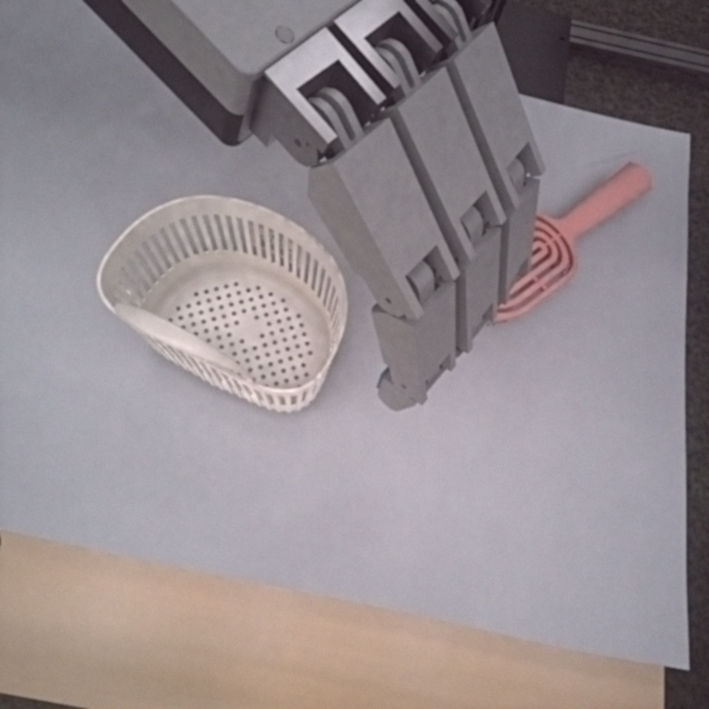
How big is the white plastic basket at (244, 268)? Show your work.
Physical size ≈ 17.2 cm
Opposite edges: (123, 232), (336, 349)
Size in the image = √((336 - 123)² + (349 - 232)²) = 243 px
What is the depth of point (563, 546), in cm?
41.1
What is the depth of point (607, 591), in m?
0.404
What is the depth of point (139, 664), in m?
0.377
